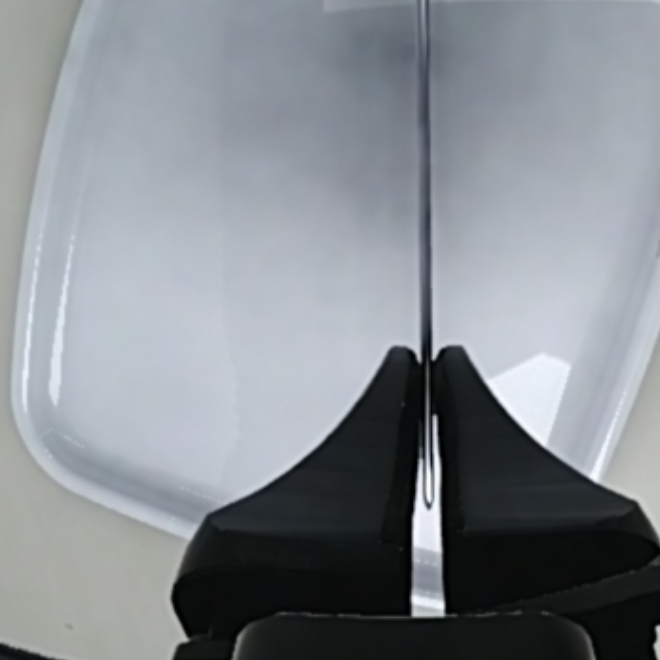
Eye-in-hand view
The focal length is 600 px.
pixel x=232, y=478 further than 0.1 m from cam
Yep.
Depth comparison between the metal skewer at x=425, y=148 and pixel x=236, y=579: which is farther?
The metal skewer at x=425, y=148.
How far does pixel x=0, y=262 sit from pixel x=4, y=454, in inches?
~3.0 in.
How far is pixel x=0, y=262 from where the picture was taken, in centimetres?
~19.6 cm.
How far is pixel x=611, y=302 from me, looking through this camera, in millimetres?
~159 mm.
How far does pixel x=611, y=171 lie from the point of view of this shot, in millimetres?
~151 mm.
